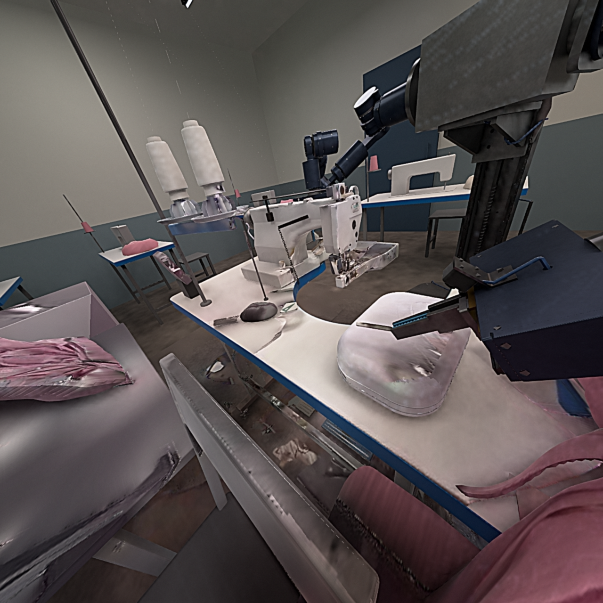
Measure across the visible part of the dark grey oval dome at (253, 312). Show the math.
True size ≈ 11.0 cm
Endpoints: (240, 315), (277, 308)
Size in pixels = √((277 − 240)² + (315 − 308)²) = 38 px
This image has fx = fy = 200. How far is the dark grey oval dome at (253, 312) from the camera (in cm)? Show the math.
Distance = focal length × true size ÷ size in pixels = 200 × 11.0 ÷ 38 = 57.9 cm
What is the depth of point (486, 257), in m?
0.23
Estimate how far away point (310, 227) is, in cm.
63.5
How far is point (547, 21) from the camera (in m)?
0.40
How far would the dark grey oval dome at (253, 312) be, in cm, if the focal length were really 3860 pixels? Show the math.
Distance = focal length × true size ÷ size in pixels = 3860 × 11.0 ÷ 38 = 1117.4 cm
